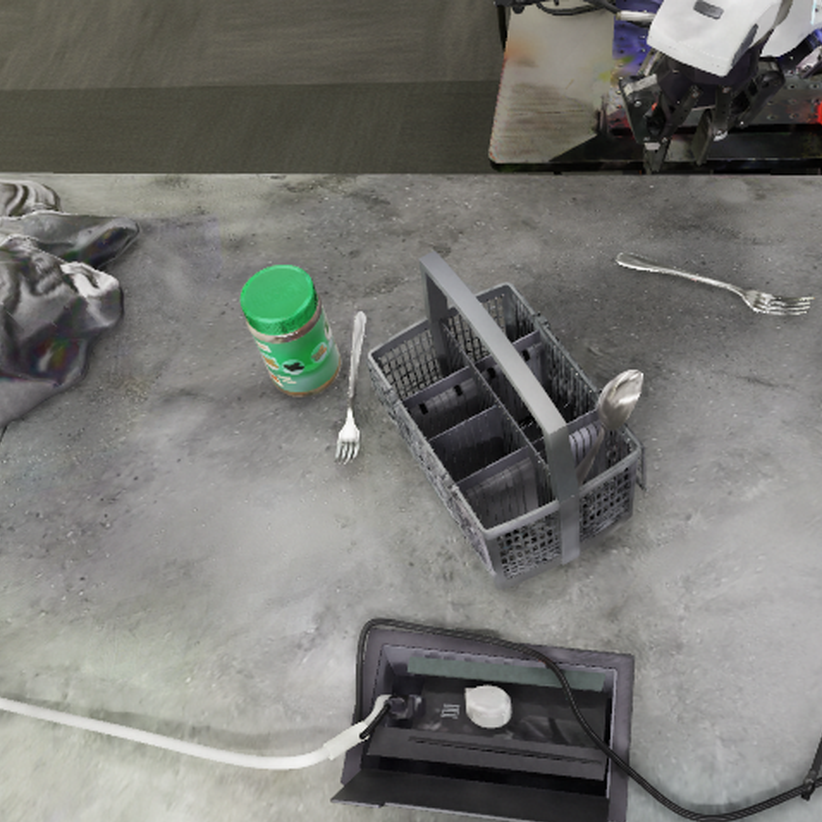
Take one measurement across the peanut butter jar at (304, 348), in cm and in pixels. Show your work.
True span ~ 7.2 cm
Opposite edges: (264, 363), (333, 339)
Apparent span = sqrt((333 - 264)**2 + (363 - 339)**2) = 73 px
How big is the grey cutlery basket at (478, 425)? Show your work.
True span ~ 26.3 cm
Opposite edges: (423, 296), (589, 546)
Apparent span = sqrt((589 - 423)**2 + (546 - 296)**2) = 300 px
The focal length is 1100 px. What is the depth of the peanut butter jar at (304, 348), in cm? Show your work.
Distance from the camera = focal length * true span / apparent span = 1100 * 7.2 / 73 = 108.5 cm
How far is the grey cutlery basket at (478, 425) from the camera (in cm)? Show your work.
Distance from the camera = focal length * true span / apparent span = 1100 * 26.3 / 300 = 96.4 cm
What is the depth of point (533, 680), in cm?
92.5
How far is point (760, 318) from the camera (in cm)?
107.9
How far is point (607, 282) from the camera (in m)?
1.137
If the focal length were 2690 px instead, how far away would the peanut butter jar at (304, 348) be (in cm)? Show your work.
Distance from the camera = focal length * true span / apparent span = 2690 * 7.2 / 73 = 265.3 cm
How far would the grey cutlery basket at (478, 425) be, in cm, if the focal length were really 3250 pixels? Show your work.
Distance from the camera = focal length * true span / apparent span = 3250 * 26.3 / 300 = 284.9 cm
